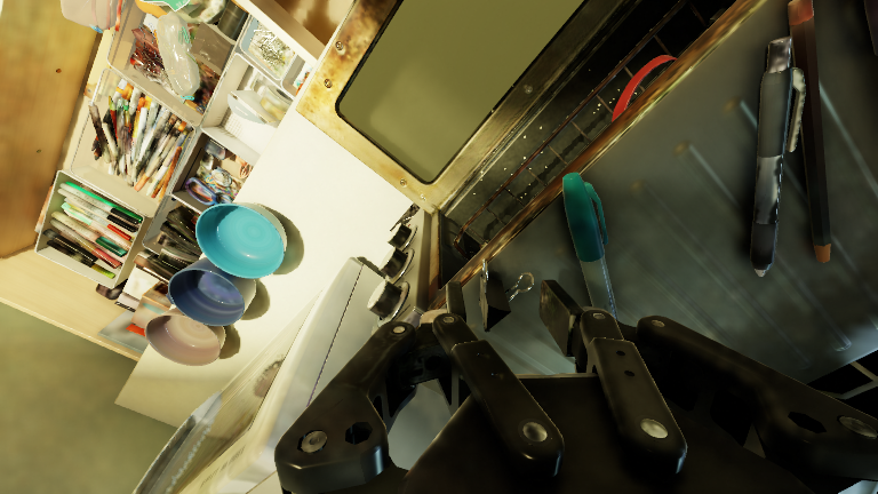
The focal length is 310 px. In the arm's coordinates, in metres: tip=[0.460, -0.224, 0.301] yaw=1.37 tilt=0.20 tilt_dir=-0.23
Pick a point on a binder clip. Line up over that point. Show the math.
Binder clip: pixel (492, 288)
Going straight down, the gripper lands at: (464, 177)
Error right in the image ≈ 0.003 m
Error up in the image ≈ -0.018 m
Image right, in the arm's axes = (cos(yaw), sin(yaw)) = (cos(1.37), sin(1.37)) = (0.199, 0.980)
Image up, in the arm's axes = (-sin(yaw), cos(yaw)) = (-0.980, 0.199)
Move = error right × image right + error up × image up = 0.003 × (0.199, 0.980) + (-0.018) × (-0.980, 0.199) = (0.018, -0.001) m
Target = tip + move = (0.460, -0.224) + (0.018, -0.001) = (0.478, -0.225) m
Distance to move = √(0.018² + (-0.001)²) = 0.018 m
Lined up already (within 0.02 m)? 0.018 < 0.02, so yes
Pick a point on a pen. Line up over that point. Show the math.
Pen: pixel (782, 81)
Going straight down, the gripper lands at: (464, 177)
Error right in the image ≈ 0.132 m
Error up in the image ≈ 0.099 m
Image right, in the arm's axes = (cos(yaw), sin(yaw)) = (cos(1.37), sin(1.37)) = (0.199, 0.980)
Image up, in the arm's axes = (-sin(yaw), cos(yaw)) = (-0.980, 0.199)
Move = error right × image right + error up × image up = 0.132 × (0.199, 0.980) + 0.099 × (-0.980, 0.199) = (-0.071, 0.149) m
Target = tip + move = (0.460, -0.224) + (-0.071, 0.149) = (0.389, -0.075) m
Distance to move = √((-0.071)² + 0.149²) = 0.165 m
Lined up already (within 0.02 m)? 0.165 ≥ 0.02, so no
